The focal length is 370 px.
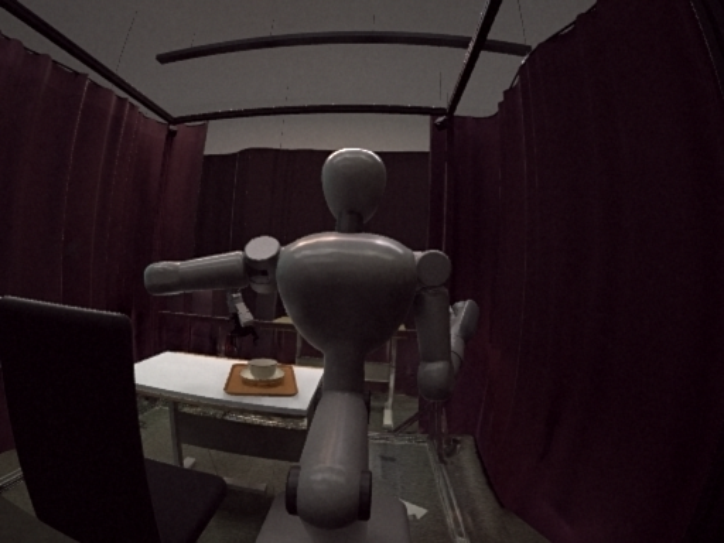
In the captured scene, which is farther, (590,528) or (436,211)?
(436,211)

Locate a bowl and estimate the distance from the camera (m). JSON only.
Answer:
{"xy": [262, 372], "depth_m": 1.318}

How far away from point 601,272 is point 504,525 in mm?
1160

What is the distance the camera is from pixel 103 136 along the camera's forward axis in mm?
1949

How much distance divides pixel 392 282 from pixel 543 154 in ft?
3.671

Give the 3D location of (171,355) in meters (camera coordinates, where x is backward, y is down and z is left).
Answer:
(-1.572, 0.397, 0.896)

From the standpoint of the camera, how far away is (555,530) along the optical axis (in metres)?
1.130

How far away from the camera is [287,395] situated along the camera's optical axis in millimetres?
1209

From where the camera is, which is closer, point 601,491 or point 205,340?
point 601,491

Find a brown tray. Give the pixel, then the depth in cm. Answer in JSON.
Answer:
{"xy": [284, 386], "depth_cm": 131.6}

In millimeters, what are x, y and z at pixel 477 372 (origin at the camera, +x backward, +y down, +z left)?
(-2388, 687, -783)

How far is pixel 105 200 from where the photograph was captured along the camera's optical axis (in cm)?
206.3

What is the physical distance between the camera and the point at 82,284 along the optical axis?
190.3 cm

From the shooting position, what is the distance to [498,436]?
1797 mm

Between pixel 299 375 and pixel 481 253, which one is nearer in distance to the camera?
pixel 299 375

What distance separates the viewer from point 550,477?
1258 millimetres

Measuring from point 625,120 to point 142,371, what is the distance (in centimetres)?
204.4

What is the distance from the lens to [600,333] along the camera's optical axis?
3.737 feet

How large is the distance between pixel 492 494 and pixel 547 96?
6.343ft
